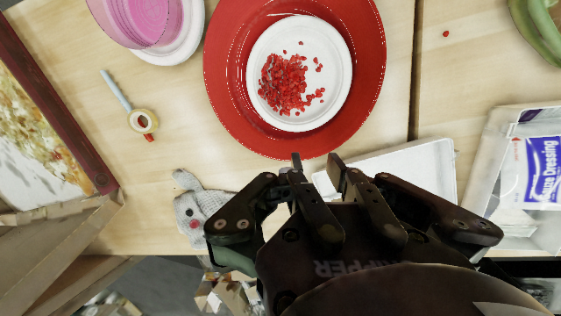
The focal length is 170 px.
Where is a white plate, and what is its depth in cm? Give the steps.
Pixel: (316, 41)
Opposite edges: (246, 73), (352, 73)
Size in the image = 352 − 246 = 106 px
Real size ≈ 15.2 cm
Distance from the camera = focal length × real size / size in the image = 170 × 15.2 / 106 = 24.4 cm
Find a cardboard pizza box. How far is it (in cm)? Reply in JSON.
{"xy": [40, 243], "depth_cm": 39.5}
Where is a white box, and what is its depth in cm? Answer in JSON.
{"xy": [475, 200], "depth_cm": 27.2}
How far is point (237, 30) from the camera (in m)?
0.242
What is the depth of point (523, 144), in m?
0.225
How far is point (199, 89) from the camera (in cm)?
29.9
